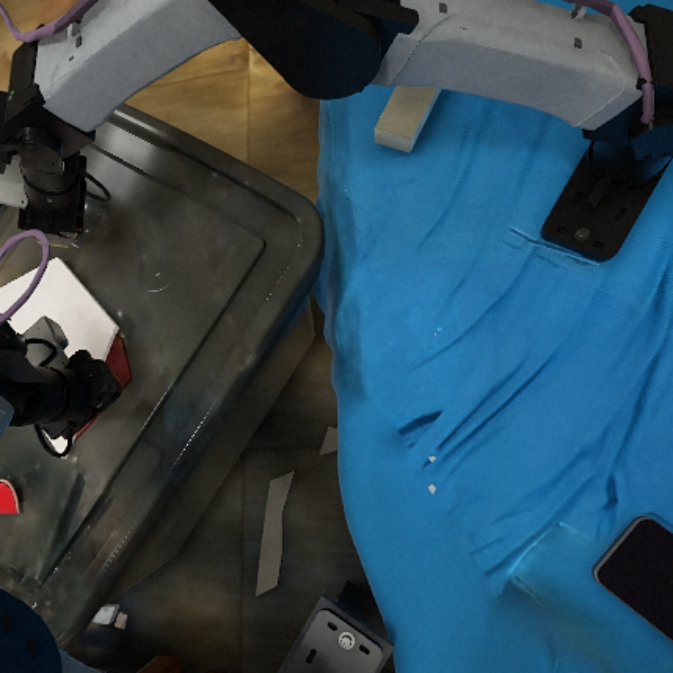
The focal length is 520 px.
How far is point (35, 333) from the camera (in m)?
0.590
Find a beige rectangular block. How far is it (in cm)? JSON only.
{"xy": [408, 126], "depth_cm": 56.1}
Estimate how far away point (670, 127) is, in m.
0.384
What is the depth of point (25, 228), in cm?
57.5
